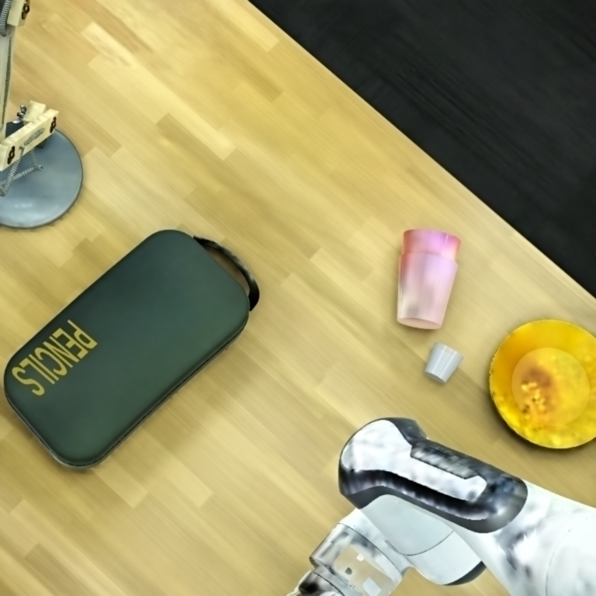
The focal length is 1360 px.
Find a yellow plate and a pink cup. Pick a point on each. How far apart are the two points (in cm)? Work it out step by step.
Yellow plate: at (529, 387), depth ≈ 175.6 cm
Pink cup: at (412, 237), depth ≈ 173.8 cm
Difference in the image plane ≈ 24.7 cm
Depth difference = 175.6 - 173.8 = 1.8 cm
Total distance = √(difference in the image plane² + depth difference²) = √(24.7² + 1.8²) = 24.8 cm
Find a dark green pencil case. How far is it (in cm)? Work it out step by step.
Location: (195, 303)
Edges: (84, 290), (176, 391)
Size in the image = √((176 - 84)² + (391 - 290)²) = 137 px
Physical size ≈ 16.6 cm
Distance from the camera = focal length · physical size / size in the image = 1360 · 16.6 / 137 = 164.8 cm
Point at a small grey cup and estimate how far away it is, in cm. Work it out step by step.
Location: (434, 369)
Edges: (434, 379), (450, 347)
Size in the image = √((450 - 434)² + (379 - 347)²) = 36 px
Physical size ≈ 4.7 cm
Distance from the camera = focal length · physical size / size in the image = 1360 · 4.7 / 36 = 177.6 cm
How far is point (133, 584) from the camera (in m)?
1.629
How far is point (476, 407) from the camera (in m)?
1.746
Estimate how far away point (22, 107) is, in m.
1.724
